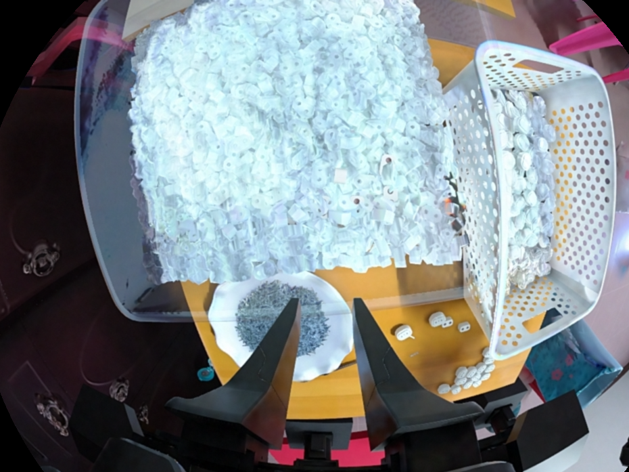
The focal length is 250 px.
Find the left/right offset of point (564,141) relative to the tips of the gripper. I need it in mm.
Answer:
That's 305 millimetres right.
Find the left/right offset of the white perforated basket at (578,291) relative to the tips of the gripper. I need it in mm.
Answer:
That's 357 millimetres right.
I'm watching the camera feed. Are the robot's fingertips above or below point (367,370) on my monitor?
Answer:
In the image, the robot's fingertips are above point (367,370).
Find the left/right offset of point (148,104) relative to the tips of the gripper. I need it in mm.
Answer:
That's 157 millimetres left.
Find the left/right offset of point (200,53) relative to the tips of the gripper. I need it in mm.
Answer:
That's 102 millimetres left.
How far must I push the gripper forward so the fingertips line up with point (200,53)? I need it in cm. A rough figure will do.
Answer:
About 12 centimetres along the axis.
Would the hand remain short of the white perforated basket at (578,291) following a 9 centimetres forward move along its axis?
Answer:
no
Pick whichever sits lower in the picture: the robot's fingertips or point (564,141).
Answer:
In the picture, the robot's fingertips appear lower than point (564,141).
